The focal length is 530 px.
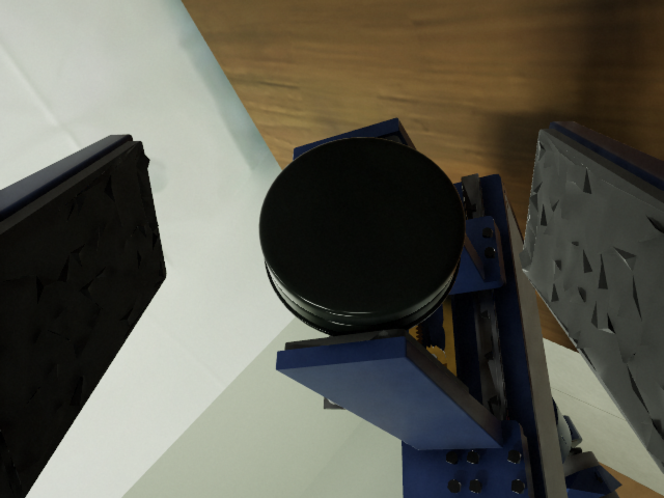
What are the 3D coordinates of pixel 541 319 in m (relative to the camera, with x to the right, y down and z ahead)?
(0.151, 0.050, 0.379)

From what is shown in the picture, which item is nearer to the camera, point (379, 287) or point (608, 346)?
point (608, 346)

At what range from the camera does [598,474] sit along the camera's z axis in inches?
12.58

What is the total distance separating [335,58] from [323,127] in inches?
3.08

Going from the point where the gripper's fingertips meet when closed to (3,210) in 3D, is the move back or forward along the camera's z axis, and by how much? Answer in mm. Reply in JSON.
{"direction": "back", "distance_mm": 36}

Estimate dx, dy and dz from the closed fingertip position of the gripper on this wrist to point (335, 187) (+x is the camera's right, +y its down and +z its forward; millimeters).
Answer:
(-1, -5, 13)

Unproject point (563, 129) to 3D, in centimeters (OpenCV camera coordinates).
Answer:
(3.5, -1.8, 8.0)

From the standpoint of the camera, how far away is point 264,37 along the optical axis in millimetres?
362

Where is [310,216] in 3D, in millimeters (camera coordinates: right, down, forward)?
(-4, -6, 101)

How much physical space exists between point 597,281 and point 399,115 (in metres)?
0.27

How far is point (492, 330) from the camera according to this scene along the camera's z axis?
7.23 inches

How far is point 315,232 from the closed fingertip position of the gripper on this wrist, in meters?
0.01

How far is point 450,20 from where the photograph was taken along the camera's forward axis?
240 mm

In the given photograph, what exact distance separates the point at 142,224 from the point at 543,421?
0.17 m

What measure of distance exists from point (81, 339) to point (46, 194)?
18 mm

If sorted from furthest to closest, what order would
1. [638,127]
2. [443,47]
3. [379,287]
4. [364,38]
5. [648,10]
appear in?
[364,38] > [443,47] > [638,127] > [648,10] > [379,287]

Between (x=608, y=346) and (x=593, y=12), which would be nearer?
(x=608, y=346)

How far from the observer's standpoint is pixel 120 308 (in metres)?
0.08

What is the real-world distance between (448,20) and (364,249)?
184 mm

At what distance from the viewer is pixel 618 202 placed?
0.06 metres

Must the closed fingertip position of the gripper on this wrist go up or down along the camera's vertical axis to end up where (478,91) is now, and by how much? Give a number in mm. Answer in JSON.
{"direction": "up", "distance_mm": 71}

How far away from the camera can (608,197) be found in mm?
62

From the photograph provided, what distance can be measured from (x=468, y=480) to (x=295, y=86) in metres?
0.30

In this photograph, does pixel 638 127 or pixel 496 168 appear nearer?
pixel 638 127

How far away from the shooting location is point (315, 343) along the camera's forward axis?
101 mm

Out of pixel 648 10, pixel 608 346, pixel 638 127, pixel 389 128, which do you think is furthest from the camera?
pixel 638 127

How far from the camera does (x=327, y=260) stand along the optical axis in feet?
0.32
